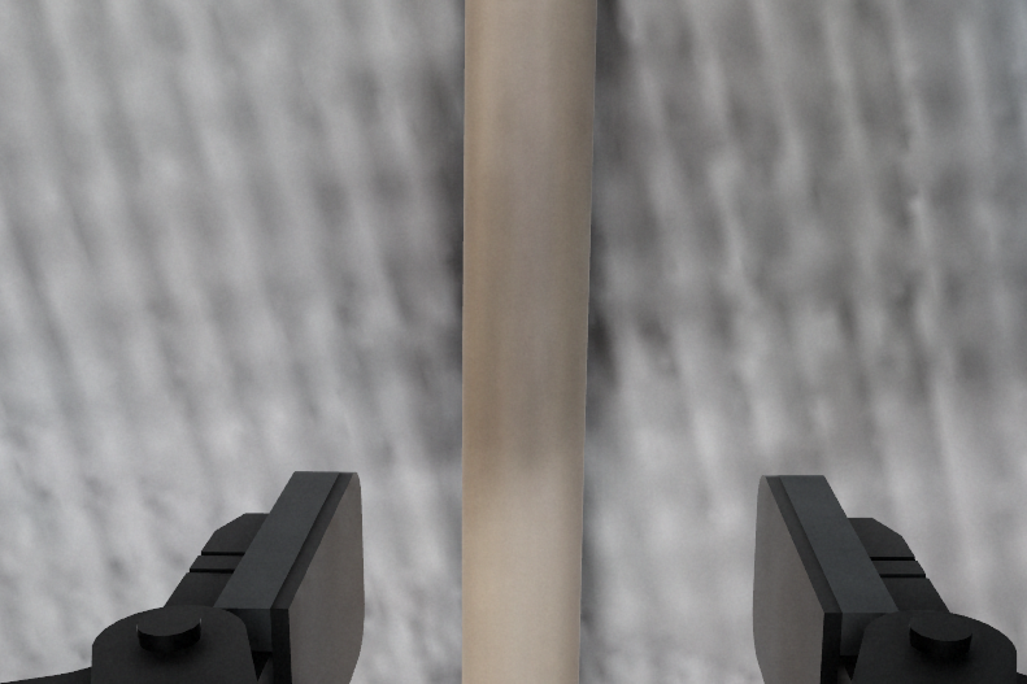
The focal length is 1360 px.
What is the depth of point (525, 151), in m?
0.16
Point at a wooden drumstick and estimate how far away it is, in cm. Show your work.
Location: (517, 21)
Endpoints: (462, 309), (588, 310)
Apparent span = √((588 − 462)² + (310 − 309)²) = 126 px
Real span ≈ 1.5 cm
Distance from the camera = focal length × real span ÷ apparent span = 1360 × 1.5 ÷ 126 = 16.2 cm
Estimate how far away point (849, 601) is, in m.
0.12
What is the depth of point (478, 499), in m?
0.17
